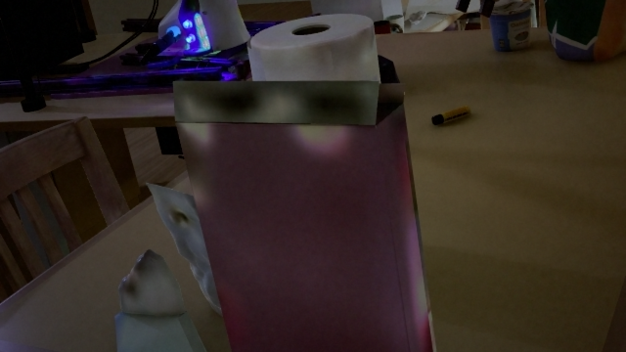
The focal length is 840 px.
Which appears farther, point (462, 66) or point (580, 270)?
point (462, 66)

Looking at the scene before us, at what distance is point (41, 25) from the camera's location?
1945 mm

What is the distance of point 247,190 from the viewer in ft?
2.293

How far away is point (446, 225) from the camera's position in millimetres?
1055

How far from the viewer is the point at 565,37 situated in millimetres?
1577

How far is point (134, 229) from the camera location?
120.6 centimetres

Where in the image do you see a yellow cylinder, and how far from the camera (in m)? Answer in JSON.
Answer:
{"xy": [450, 113], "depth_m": 1.385}

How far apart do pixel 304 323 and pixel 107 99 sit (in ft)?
3.637

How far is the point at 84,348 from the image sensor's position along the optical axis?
93.1 centimetres

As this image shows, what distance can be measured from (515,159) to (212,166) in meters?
0.624

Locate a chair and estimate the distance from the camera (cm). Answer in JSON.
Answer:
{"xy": [45, 155], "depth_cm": 135.4}

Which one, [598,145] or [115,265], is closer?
[115,265]

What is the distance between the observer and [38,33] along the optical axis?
193.7cm

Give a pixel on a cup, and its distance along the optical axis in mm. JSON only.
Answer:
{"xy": [511, 32], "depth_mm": 1680}

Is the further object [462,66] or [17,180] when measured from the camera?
[462,66]

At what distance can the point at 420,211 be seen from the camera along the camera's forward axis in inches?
43.42

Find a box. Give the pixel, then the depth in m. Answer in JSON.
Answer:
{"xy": [320, 162], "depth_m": 0.653}

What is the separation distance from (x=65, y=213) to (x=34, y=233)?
2.482 feet

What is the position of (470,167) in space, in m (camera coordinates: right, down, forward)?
(0.227, -0.012, 1.206)

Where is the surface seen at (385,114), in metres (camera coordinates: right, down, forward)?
(0.055, -0.046, 0.633)

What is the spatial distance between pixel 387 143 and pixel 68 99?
4.206ft
